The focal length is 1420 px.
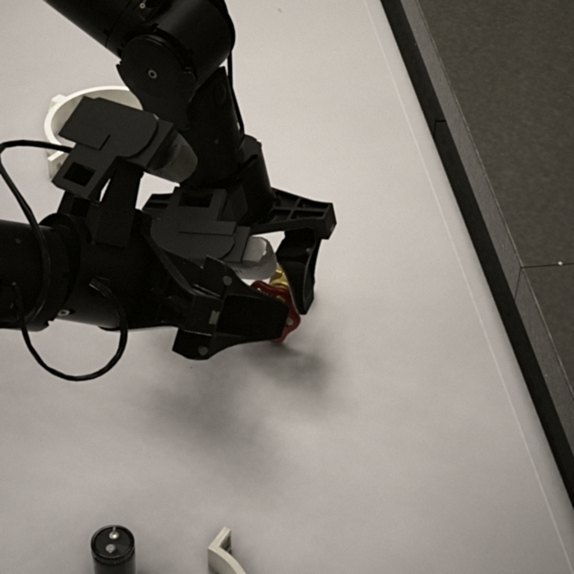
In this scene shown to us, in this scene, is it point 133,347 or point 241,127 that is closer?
point 241,127

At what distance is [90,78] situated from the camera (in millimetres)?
1360

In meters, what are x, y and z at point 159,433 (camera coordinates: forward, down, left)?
(1.027, 0.106, 0.092)

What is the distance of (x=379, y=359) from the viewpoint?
1.088 metres

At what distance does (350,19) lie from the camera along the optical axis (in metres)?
1.450

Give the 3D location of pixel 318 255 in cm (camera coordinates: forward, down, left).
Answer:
(117.6, -2.6, -2.6)

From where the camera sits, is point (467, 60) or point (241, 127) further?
point (467, 60)

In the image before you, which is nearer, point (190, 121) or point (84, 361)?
point (190, 121)

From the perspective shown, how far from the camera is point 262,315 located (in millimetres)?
807

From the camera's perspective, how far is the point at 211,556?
3.053 feet

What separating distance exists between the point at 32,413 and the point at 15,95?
16.21 inches

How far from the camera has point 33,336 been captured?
1097mm

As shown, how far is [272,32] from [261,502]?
1.984 feet

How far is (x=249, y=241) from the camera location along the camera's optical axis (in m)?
0.941

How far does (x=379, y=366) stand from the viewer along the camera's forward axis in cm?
108.3

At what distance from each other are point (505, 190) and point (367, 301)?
14.1 centimetres

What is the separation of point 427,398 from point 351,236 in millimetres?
193
